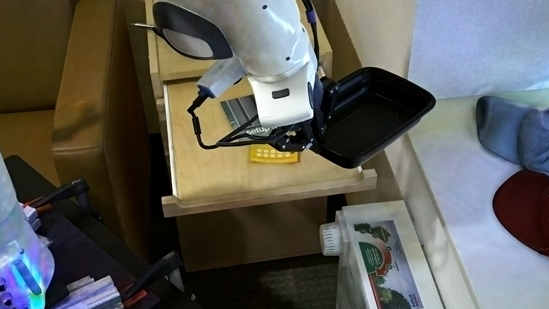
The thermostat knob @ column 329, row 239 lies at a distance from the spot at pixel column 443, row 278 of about 0.2 metres.
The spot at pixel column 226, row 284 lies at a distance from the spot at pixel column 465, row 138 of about 1.0 metres.
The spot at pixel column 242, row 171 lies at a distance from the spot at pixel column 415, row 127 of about 0.3 metres.
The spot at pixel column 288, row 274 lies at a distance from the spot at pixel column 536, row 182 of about 1.0 metres.
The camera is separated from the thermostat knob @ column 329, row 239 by 1.3 metres.
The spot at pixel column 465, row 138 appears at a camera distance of 1.2 metres.
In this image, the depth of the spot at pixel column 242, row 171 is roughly 1.3 metres.
